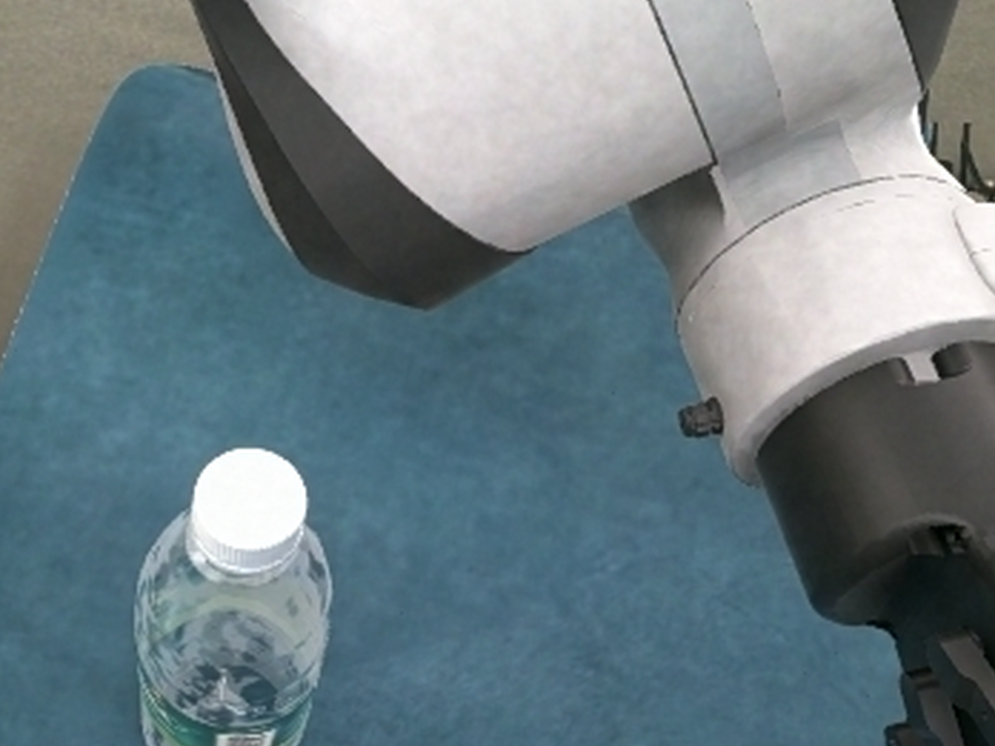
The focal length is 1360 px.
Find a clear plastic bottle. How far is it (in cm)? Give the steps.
Location: (207, 664)
Edges: (134, 641), (323, 660)
Apparent size = sqrt((323 - 134)^2 + (660 - 641)^2) = 190 px
True size: about 6.1 cm
Distance from the camera = focal length * true size / apparent size = 1360 * 6.1 / 190 = 43.7 cm
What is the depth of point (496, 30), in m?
0.31
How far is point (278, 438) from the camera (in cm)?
62.3
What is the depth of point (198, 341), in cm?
63.8
